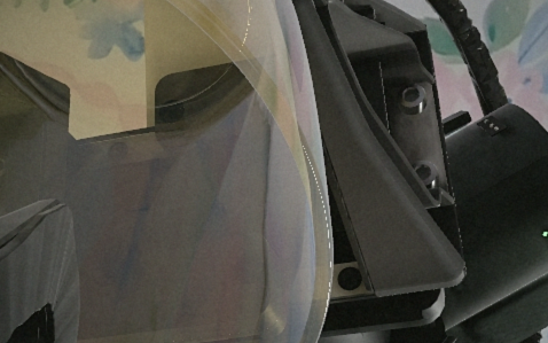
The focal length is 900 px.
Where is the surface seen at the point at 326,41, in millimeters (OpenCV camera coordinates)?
(9, -21, 151)

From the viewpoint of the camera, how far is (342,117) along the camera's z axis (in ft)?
0.523

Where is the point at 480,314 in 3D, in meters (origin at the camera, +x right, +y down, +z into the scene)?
(0.070, 0.049, 0.307)

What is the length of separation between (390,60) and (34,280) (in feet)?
0.423

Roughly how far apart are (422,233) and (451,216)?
1.8 centimetres

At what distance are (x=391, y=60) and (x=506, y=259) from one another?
10.8cm

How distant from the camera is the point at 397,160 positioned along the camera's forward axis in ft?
0.579

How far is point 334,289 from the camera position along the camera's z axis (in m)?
0.215

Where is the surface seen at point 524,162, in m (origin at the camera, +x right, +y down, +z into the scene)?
(0.079, -0.003, 0.287)

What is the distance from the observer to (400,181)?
0.172m

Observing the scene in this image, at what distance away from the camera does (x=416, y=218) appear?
177mm

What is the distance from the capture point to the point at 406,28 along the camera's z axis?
0.213m

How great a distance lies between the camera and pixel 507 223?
284 millimetres

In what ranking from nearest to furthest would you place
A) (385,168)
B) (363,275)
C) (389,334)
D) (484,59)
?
(385,168)
(363,275)
(389,334)
(484,59)

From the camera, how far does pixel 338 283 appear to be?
0.216m

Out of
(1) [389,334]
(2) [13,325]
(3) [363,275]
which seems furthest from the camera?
(1) [389,334]

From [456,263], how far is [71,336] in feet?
0.329

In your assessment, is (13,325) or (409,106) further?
(409,106)

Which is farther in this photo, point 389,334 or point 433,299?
point 389,334

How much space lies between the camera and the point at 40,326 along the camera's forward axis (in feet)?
0.333

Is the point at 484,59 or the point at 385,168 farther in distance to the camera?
the point at 484,59

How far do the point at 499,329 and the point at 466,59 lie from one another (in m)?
0.109

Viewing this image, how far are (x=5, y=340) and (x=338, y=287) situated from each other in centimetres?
14.0
